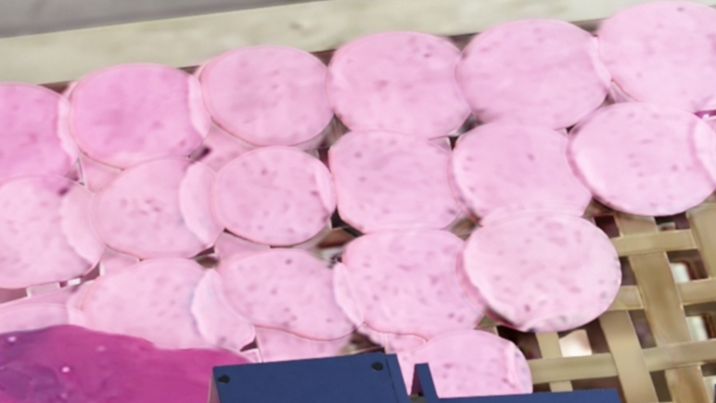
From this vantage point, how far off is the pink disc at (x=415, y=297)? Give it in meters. 2.17
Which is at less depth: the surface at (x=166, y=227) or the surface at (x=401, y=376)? surface at (x=401, y=376)
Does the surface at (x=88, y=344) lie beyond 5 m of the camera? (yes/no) No.
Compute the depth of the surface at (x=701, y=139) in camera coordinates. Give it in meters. 2.24
